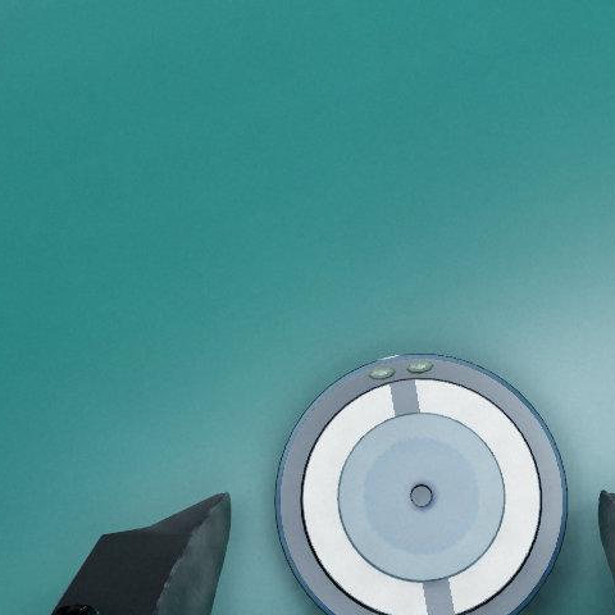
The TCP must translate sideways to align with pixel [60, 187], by 0.067 meters left.
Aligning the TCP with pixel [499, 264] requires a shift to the right.
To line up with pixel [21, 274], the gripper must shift left.
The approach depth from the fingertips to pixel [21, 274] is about 0.026 meters.
